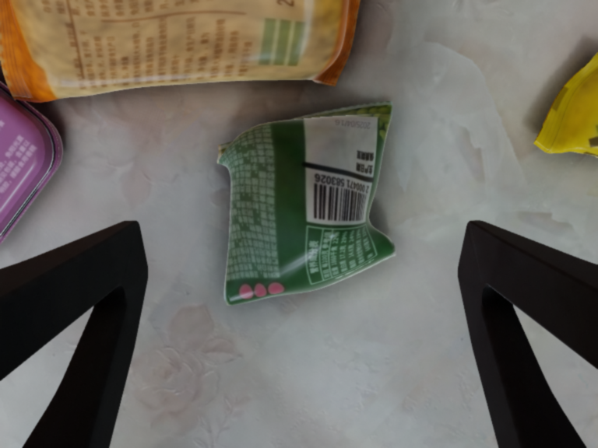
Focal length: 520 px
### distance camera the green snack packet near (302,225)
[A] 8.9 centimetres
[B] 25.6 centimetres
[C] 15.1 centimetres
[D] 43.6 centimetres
[C] 15.1 centimetres

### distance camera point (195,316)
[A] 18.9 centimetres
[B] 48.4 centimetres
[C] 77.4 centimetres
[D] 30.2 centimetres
[A] 18.9 centimetres

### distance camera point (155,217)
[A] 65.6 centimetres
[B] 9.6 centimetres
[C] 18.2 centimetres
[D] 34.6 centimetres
[C] 18.2 centimetres

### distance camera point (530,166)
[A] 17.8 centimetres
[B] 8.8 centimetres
[A] 17.8 centimetres

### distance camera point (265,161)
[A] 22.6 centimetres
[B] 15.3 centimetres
[B] 15.3 centimetres

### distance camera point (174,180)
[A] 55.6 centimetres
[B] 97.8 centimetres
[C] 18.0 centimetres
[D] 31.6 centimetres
[C] 18.0 centimetres

